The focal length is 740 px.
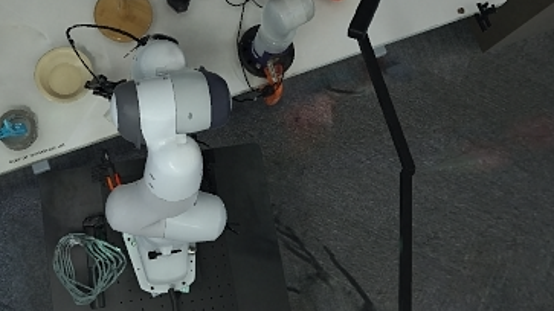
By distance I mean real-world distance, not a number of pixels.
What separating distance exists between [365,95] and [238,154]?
3.464ft

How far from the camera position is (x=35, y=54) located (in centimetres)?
197.8

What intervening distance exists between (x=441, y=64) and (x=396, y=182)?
521 millimetres

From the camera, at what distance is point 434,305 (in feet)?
9.276

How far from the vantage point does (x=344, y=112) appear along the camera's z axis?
2.915m

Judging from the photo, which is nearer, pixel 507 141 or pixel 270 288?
pixel 270 288

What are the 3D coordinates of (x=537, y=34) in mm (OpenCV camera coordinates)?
(1040, -493, 3150)

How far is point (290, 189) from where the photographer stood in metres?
2.808

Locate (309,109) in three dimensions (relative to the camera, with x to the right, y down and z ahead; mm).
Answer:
(119, -179, 2889)

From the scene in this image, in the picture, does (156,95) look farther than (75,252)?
No

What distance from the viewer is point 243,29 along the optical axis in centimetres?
211.5

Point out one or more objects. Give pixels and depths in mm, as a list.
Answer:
- wooden mug tree stand [136,11]: 2048 mm
- beige bowl [70,80]: 1958 mm

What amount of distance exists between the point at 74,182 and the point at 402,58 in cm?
156.2

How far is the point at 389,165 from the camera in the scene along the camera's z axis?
2906 mm

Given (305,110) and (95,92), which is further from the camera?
(305,110)

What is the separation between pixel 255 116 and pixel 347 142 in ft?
1.184

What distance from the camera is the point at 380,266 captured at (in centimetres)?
281.8

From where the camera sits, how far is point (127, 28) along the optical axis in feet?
6.667
